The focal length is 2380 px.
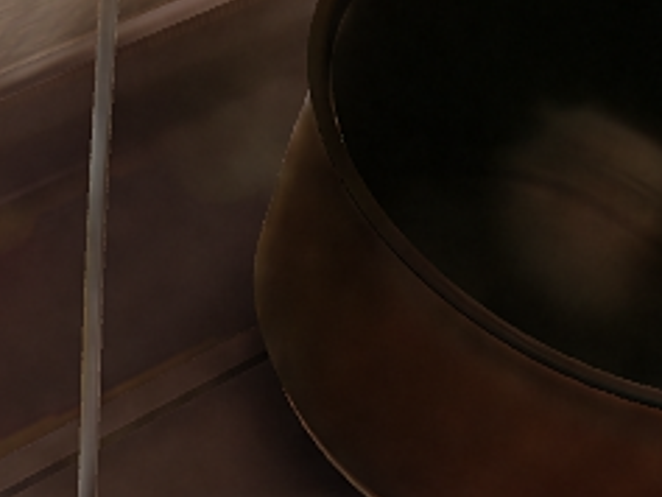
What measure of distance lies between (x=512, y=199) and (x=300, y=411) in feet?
0.553

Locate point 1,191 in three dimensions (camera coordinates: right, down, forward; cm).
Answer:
(-12.1, -2.1, 87.0)

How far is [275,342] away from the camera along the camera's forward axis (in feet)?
2.704

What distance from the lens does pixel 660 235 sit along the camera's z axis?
94.8 cm

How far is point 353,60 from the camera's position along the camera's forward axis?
34.09 inches

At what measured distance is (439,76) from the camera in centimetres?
91.5

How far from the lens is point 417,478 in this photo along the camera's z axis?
789 mm

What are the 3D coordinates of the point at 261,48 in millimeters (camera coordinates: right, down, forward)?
(-27, -78, 933)

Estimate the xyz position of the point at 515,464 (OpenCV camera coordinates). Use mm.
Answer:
(58, 68, 764)

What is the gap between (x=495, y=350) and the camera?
0.735 meters

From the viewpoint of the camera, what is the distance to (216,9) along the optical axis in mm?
884

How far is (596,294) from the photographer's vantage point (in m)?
0.927

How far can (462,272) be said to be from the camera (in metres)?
0.913
